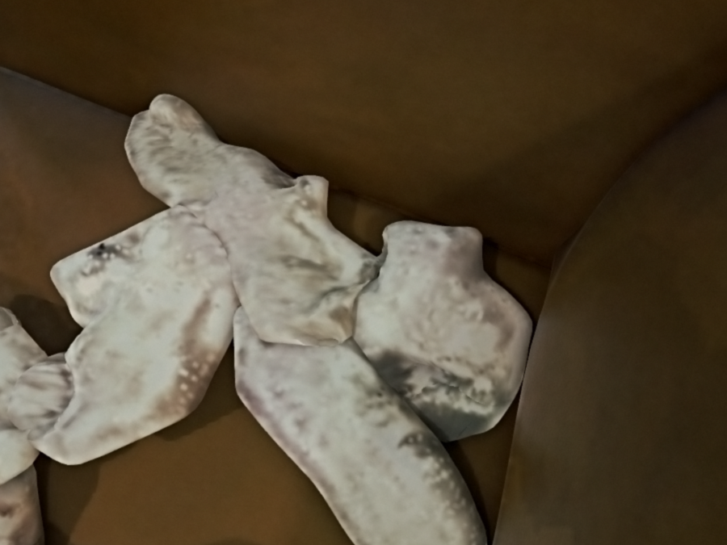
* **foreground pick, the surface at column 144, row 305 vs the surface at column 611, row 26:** the surface at column 611, row 26
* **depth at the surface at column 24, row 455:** 0.167m
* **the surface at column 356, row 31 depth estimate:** 0.215m
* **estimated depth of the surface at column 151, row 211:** 0.290m
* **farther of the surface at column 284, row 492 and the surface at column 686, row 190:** the surface at column 284, row 492
